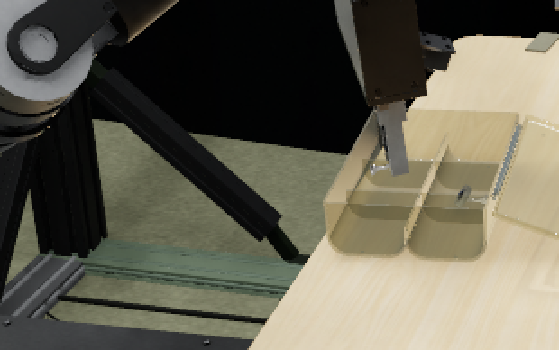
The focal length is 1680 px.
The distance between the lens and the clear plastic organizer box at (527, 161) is 1.3 m.
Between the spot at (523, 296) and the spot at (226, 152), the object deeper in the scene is the spot at (226, 152).
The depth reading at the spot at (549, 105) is 1.5 m.
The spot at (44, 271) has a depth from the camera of 2.5 m.
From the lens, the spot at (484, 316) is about 1.1 m away.
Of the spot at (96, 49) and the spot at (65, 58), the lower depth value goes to the spot at (65, 58).
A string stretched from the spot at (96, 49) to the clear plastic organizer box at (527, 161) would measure 0.4 m.
